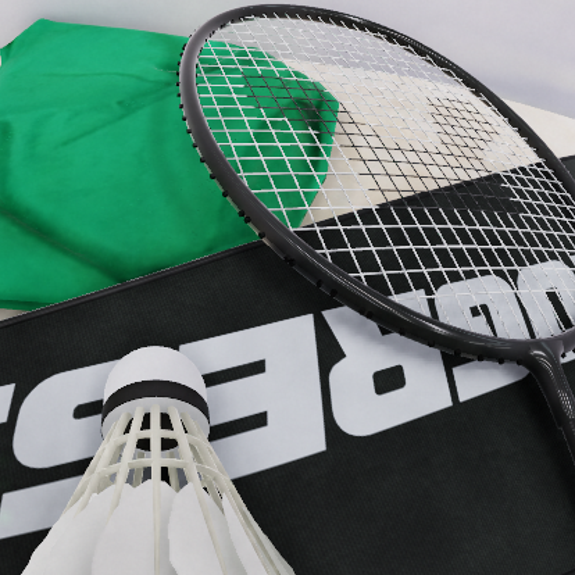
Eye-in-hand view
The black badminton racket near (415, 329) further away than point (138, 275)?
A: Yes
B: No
B
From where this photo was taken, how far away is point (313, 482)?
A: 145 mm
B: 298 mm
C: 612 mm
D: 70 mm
A
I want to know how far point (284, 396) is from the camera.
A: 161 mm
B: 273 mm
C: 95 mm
A
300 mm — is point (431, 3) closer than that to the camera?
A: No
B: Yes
A
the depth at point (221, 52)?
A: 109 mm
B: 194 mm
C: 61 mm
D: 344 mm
D
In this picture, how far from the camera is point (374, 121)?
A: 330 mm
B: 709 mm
A
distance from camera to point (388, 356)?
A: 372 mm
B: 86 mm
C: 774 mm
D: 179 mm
D
